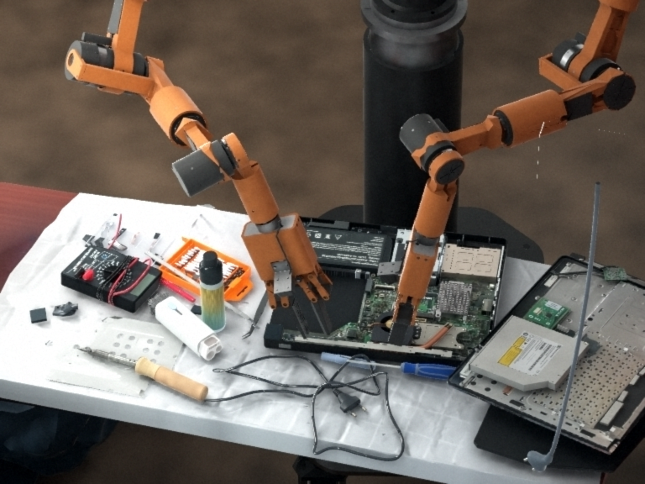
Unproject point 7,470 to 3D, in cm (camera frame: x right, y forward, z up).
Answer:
(-57.3, 461.1, -41.6)

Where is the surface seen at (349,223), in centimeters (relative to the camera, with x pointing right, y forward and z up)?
(4.3, 397.8, 2.8)

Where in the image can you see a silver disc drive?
(542, 364)

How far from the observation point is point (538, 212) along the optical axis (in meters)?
5.106

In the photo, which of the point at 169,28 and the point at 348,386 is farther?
the point at 169,28

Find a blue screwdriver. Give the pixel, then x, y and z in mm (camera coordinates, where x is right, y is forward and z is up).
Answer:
[424, 370], at (151, 3746, -189)

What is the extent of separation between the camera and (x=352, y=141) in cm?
526.9

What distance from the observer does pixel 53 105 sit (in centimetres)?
536.5

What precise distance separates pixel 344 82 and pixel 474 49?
11.82 inches

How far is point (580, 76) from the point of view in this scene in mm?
3689

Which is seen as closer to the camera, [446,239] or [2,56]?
[446,239]

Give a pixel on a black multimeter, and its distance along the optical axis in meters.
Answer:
[130, 280], 3.877 meters

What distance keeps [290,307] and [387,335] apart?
6.97 inches

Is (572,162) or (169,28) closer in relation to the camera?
(572,162)

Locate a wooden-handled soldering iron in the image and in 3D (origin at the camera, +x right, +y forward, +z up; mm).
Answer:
[148,369], at (-257, 3748, -188)

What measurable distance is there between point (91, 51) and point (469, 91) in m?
1.777

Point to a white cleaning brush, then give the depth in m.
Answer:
[190,336], 3.783 m

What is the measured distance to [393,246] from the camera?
3959mm

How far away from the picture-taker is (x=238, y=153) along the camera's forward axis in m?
3.531

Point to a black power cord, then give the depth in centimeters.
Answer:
[343, 397], 371.7 centimeters

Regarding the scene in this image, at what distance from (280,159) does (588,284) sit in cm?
203.4

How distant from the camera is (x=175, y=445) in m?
4.661

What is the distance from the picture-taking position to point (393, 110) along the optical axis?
13.008ft
